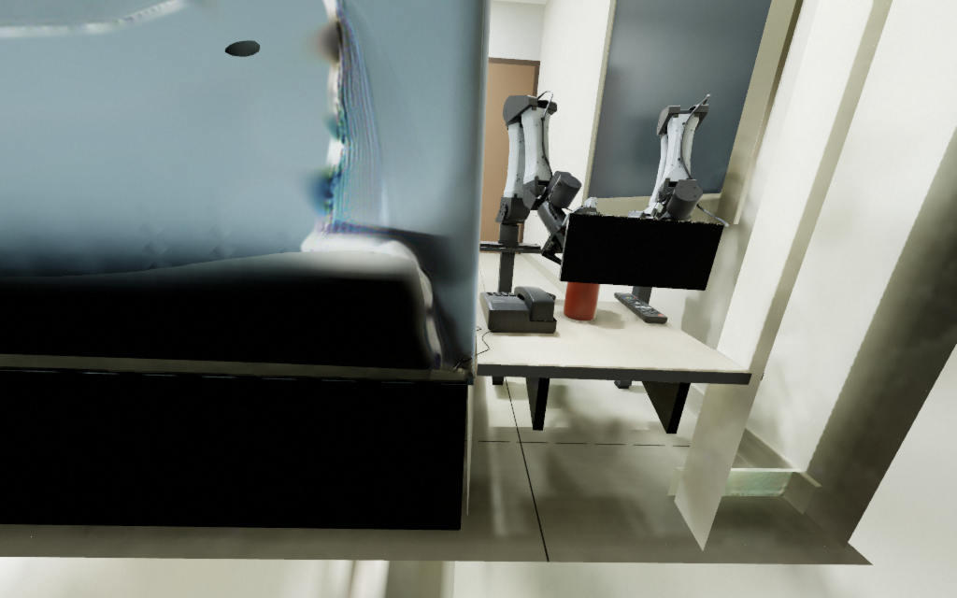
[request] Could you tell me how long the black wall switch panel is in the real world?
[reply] ~22.7cm
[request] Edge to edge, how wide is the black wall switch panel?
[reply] ~10.1cm
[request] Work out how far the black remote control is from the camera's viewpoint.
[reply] ~73.9cm
